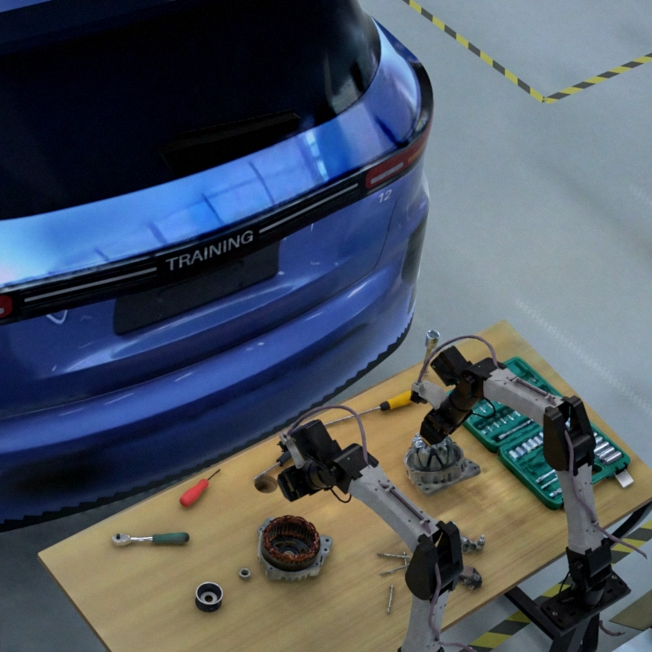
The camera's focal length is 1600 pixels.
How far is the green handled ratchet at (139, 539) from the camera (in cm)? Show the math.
Physical size ~ 16.1 cm
Endpoints: (112, 540), (189, 538)
Size in the image = sqrt((189 - 112)**2 + (540 - 538)**2) = 77 px
Depth = focal length * physical size / size in the image = 1600 * 16.1 / 77 = 334.5 cm
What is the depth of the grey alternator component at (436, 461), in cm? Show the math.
Physical size ~ 13.7 cm
Endpoints: (407, 476), (462, 450)
Size in the image = sqrt((462 - 407)**2 + (476 - 450)**2) = 61 px
Depth = focal length * physical size / size in the image = 1600 * 13.7 / 61 = 359.3 cm
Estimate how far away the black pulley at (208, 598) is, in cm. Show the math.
Physical size ~ 6.1 cm
Endpoints: (208, 612), (210, 582)
Size in the image = sqrt((210 - 208)**2 + (612 - 582)**2) = 30 px
Depth = focal length * physical size / size in the image = 1600 * 6.1 / 30 = 325.3 cm
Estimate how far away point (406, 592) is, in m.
3.365
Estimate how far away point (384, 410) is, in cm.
371.6
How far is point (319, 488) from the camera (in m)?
3.071
